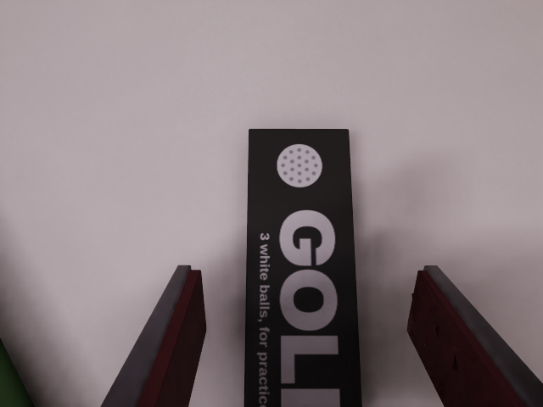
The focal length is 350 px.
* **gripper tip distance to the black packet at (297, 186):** 51 millimetres
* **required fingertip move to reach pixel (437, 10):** right 84 millimetres, up 88 millimetres, forward 143 millimetres
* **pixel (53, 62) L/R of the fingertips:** left
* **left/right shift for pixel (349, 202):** right 21 millimetres
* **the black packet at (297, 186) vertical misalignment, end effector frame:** up 17 millimetres
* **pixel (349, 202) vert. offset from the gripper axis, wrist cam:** up 11 millimetres
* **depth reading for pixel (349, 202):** 135 millimetres
